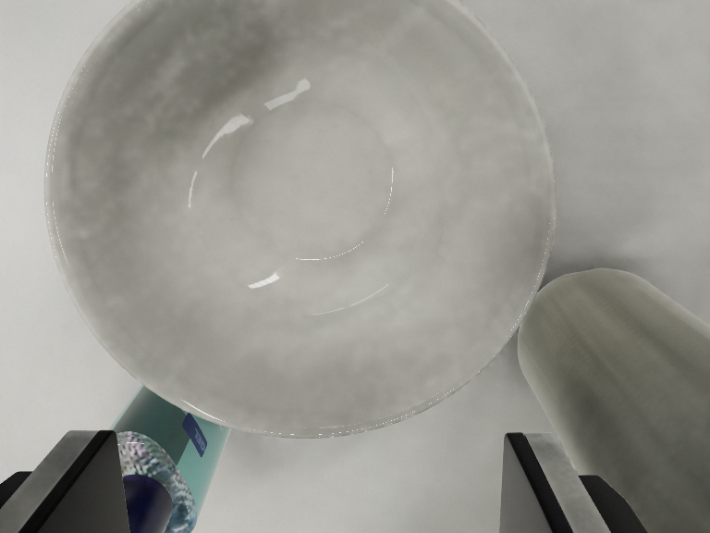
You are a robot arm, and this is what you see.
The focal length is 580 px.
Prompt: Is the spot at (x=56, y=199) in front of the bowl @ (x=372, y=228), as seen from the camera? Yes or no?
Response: Yes

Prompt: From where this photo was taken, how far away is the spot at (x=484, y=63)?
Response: I'd say 166mm.

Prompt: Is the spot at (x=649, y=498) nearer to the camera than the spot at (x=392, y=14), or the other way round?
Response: The spot at (x=649, y=498), it seems.

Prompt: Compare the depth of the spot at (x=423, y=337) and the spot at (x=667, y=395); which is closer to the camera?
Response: The nearer one is the spot at (x=667, y=395).

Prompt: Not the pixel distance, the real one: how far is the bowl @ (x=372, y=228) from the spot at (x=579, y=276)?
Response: Estimated: 90mm.

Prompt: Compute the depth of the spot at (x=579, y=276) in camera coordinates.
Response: Somewhere near 246mm.

